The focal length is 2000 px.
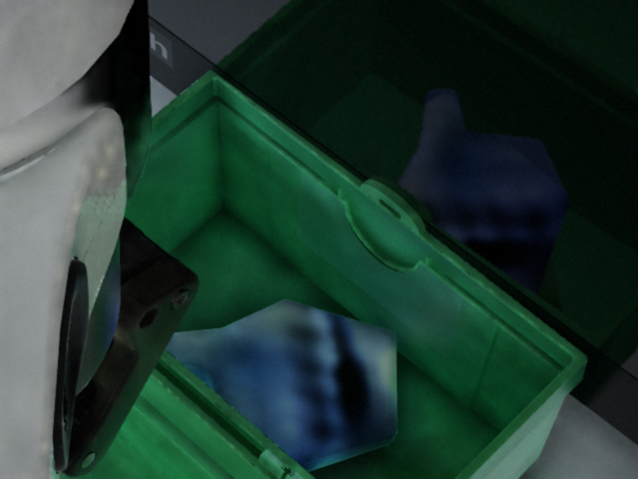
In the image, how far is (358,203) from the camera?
1.873 ft

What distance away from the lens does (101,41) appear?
307 millimetres

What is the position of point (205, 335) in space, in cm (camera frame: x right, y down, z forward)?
(-3.3, 2.8, 58.1)

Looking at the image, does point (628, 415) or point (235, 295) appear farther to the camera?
point (235, 295)

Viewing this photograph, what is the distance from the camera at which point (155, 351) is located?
0.467 metres

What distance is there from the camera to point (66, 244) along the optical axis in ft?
1.005

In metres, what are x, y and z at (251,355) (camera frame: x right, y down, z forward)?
(-0.020, 0.034, 0.580)

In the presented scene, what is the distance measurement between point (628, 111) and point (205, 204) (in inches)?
7.79

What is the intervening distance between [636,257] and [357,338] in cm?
12.3

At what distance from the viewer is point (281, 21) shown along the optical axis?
1.771ft

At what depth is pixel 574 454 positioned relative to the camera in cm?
59.0

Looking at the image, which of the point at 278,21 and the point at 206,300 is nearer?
the point at 278,21

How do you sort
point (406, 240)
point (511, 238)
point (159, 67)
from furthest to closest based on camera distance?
point (159, 67)
point (406, 240)
point (511, 238)

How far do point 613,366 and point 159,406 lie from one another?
0.123 metres

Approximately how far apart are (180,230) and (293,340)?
58 millimetres

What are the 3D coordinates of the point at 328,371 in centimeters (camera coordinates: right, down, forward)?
(0.3, 3.9, 58.3)

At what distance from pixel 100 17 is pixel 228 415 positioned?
0.235 meters

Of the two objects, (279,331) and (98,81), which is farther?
(279,331)

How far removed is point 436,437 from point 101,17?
306 millimetres

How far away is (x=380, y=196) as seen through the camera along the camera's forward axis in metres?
0.559

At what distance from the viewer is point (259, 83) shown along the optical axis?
57.1 centimetres

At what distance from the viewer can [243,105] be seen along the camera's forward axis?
58.4cm

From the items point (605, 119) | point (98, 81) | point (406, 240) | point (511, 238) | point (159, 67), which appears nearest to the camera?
point (98, 81)
